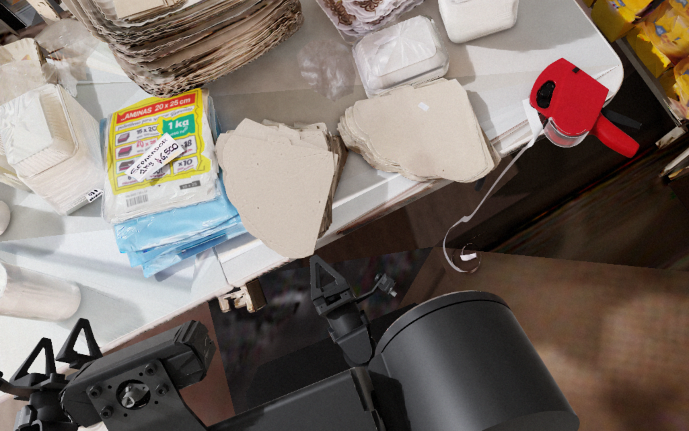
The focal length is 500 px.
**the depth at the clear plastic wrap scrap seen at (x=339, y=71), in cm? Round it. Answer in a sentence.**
Relative to the camera, the clear plastic wrap scrap seen at (x=339, y=71) sits at a depth of 110 centimetres.

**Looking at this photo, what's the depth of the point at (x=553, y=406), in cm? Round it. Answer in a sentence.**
From the lens, the point at (x=553, y=406) is about 32 centimetres away.

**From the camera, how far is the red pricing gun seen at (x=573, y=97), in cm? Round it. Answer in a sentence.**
In this image, the depth of the red pricing gun seen at (x=573, y=97) is roughly 99 centimetres.

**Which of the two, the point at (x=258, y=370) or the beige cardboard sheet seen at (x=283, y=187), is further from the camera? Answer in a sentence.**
Of the two, the point at (x=258, y=370) and the beige cardboard sheet seen at (x=283, y=187), the farther is the point at (x=258, y=370).

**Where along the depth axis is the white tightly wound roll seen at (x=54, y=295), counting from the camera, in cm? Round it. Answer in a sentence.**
From the lens, the white tightly wound roll seen at (x=54, y=295) is about 98 centimetres away.

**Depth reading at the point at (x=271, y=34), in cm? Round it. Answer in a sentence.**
From the viewpoint of this photo, the point at (x=271, y=34) is 101 centimetres away.

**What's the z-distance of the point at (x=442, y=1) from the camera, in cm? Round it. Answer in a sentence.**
From where the picture was taken, the point at (x=442, y=1) is about 101 centimetres away.

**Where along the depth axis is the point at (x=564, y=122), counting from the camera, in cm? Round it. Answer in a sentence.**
The point at (x=564, y=122) is at a depth of 98 centimetres.

